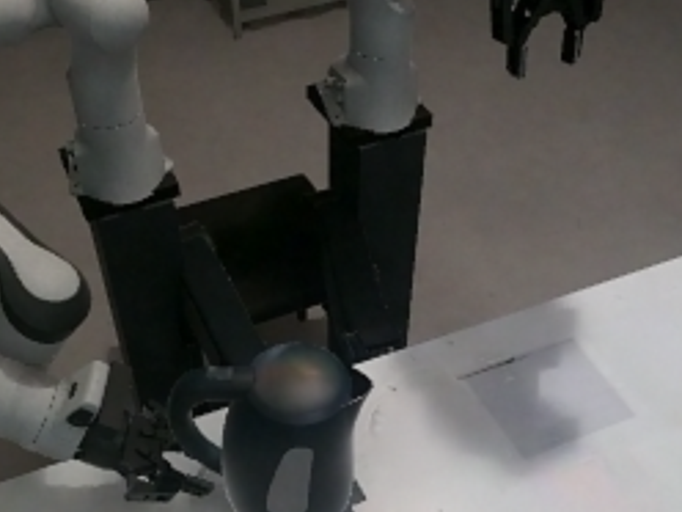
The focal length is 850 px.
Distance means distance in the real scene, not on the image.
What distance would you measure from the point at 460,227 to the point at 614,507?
1651mm

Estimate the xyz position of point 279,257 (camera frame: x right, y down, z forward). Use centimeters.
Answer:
(-13.4, 0.5, 181.0)

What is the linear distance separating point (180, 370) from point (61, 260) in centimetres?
84.5

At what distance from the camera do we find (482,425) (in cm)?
111.5

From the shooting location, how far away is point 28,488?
3.360 ft

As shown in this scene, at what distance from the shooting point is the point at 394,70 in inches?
60.70

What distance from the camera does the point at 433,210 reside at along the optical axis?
269.1cm

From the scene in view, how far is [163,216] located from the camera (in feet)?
4.873

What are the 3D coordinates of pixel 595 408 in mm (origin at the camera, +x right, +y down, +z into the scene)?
(332, 202, 1139)

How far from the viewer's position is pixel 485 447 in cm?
108.8

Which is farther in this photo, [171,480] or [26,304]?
[171,480]

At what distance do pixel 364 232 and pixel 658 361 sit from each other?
65.4 centimetres

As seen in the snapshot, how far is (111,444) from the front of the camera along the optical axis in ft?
3.067

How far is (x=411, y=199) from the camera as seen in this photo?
68.31 inches

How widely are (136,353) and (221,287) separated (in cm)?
24.6

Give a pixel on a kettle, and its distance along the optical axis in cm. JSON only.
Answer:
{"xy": [295, 417], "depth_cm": 86.7}

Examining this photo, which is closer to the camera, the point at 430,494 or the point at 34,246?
the point at 34,246

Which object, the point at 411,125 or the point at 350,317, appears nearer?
the point at 350,317
